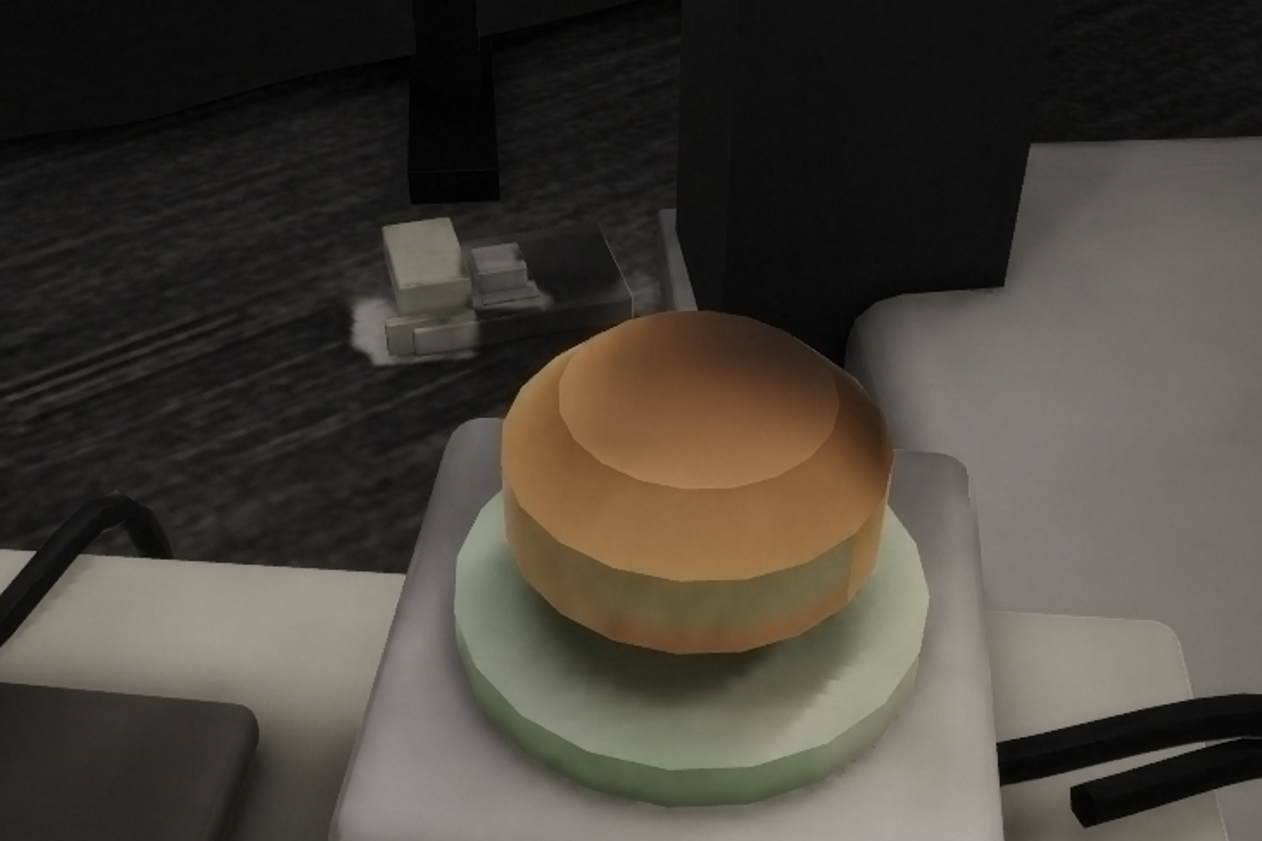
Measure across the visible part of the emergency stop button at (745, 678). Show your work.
Actual size ≈ 6.6 cm
Edges: (375, 678), (990, 678)
Size in the image = 990 − 375 = 615 px
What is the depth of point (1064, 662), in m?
0.230
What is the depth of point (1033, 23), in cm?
69.3
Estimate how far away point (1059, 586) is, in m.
0.627
